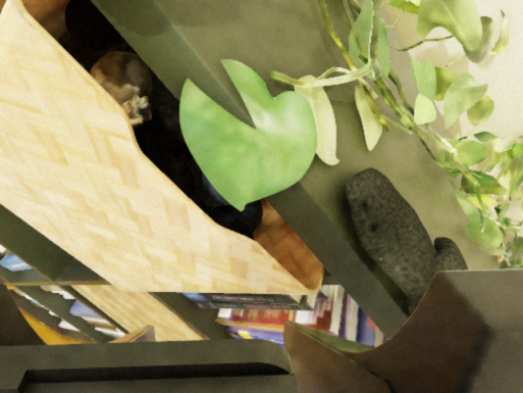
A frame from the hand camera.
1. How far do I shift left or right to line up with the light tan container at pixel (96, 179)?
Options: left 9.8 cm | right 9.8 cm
left 9.8 cm
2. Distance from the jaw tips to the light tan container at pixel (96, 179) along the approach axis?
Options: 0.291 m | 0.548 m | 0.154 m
0.154 m
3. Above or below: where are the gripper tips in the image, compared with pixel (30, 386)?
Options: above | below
above
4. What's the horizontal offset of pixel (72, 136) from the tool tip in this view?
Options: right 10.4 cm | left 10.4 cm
left 10.4 cm
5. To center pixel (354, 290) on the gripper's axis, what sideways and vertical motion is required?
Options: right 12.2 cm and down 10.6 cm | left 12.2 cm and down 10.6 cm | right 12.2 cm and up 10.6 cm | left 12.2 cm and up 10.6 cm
right 12.2 cm and down 10.6 cm
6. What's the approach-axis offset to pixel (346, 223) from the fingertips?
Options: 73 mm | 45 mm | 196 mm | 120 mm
120 mm
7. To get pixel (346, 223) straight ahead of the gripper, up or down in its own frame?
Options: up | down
down
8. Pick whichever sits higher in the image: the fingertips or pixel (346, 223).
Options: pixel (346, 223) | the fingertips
pixel (346, 223)
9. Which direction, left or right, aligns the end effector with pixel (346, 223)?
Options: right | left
right
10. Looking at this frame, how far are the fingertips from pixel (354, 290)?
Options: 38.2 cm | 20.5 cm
20.5 cm
